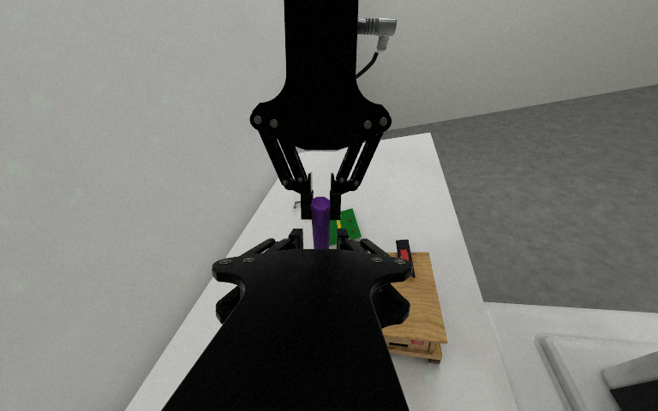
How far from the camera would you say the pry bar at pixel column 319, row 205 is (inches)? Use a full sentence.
Relative to the camera, the pry bar at pixel column 319, row 205 sits at a depth of 5.5 in.
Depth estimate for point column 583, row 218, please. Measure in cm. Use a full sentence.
From the viewpoint of this photo, point column 583, row 218 is 103.6 cm away.
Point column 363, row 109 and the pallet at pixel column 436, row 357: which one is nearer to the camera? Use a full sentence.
Out of point column 363, row 109 and the pallet at pixel column 436, row 357, closest to the camera is point column 363, row 109.
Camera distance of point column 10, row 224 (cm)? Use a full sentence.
The distance between the lens and point column 10, row 224 is 21.9 cm.
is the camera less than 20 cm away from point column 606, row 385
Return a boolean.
False
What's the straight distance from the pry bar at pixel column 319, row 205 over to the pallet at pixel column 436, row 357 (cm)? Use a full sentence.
distance from the pry bar at pixel column 319, row 205 to the pallet at pixel column 436, row 357 is roughly 21.9 cm
